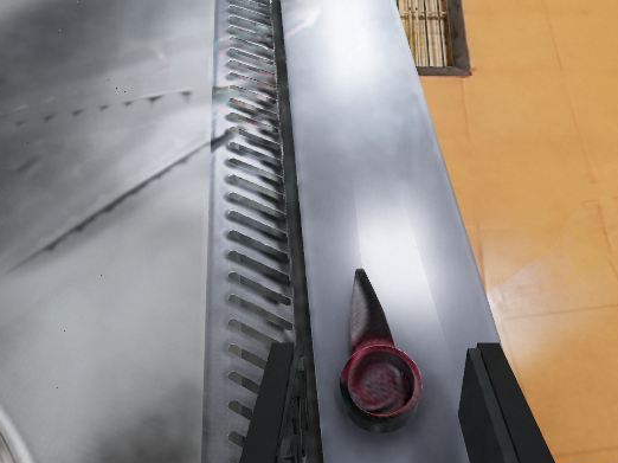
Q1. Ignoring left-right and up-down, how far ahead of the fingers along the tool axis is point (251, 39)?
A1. 293 mm

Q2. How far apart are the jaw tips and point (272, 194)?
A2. 226 mm

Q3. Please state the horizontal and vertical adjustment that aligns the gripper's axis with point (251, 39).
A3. 83 mm left, 71 mm up

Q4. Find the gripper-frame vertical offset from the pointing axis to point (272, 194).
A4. 19 mm down

